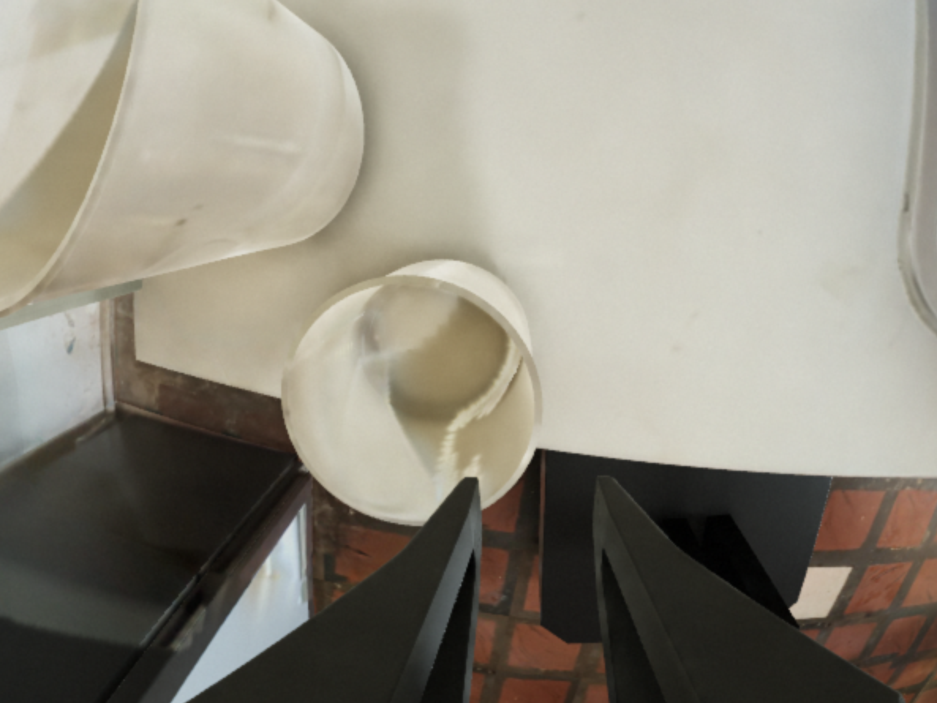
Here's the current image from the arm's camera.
Is the gripper to the left of the off-white container located at <62, 73> in the image?
No

Which way, up or down in its own camera frame, should the end effector shift to point directly at the spot at pixel <506, 179>?
Up, toward the spot at pixel <506, 179>.

Tell me the horizontal and vertical moves to align the end effector with the spot at pixel <522, 82>.
Go 0.4 centimetres to the left and 7.8 centimetres up.

Side of the cup located at <454, 359> with respect to the end effector: left or right?
I'd say left.

From the tips of the fingers, how far is it to the spot at pixel <917, 447>?
I'd put it at 19.7 centimetres.

If we only count the gripper's forward direction, how far is the off-white container located at <62, 73> from the fingertips?
Roughly 4.0 centimetres ahead of the tips.

Please report the up or down distance, in the wrist camera image, between the gripper's pointing line and the off-white container located at <62, 73>.
9.6 centimetres up.

